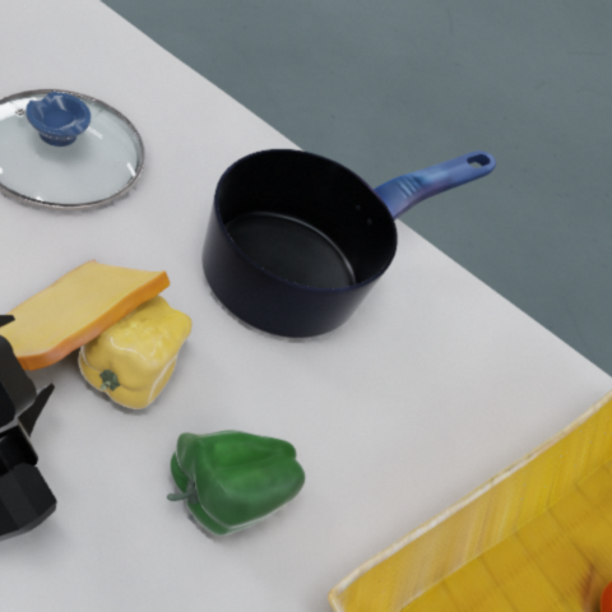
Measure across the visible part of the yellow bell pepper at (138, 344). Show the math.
True span ≈ 8.8 cm
Opposite edges: (105, 392), (168, 304)
Span in pixels = √((168 − 105)² + (392 − 304)²) = 108 px
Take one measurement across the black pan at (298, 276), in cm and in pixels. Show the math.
True span ≈ 15.1 cm
Opposite edges: (347, 321), (348, 168)
Span in pixels = √((348 − 347)² + (321 − 168)²) = 153 px
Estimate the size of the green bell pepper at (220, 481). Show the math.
True span ≈ 9.7 cm
Opposite edges: (173, 478), (302, 488)
Span in pixels = √((302 − 173)² + (488 − 478)²) = 129 px
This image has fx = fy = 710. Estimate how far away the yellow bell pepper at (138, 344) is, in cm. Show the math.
Distance = focal length × true span ÷ span in pixels = 710 × 8.8 ÷ 108 = 57.9 cm
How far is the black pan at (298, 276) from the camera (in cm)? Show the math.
Distance = focal length × true span ÷ span in pixels = 710 × 15.1 ÷ 153 = 70.1 cm
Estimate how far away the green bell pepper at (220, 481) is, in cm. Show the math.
Distance = focal length × true span ÷ span in pixels = 710 × 9.7 ÷ 129 = 53.4 cm
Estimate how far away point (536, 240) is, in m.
2.04
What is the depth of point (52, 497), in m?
0.45
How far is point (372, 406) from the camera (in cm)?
65.1
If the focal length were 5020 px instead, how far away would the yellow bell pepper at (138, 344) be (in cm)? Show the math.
Distance = focal length × true span ÷ span in pixels = 5020 × 8.8 ÷ 108 = 409.0 cm
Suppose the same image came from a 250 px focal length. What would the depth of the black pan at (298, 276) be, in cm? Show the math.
Distance = focal length × true span ÷ span in pixels = 250 × 15.1 ÷ 153 = 24.7 cm
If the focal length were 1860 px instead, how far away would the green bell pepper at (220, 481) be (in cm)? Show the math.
Distance = focal length × true span ÷ span in pixels = 1860 × 9.7 ÷ 129 = 139.9 cm
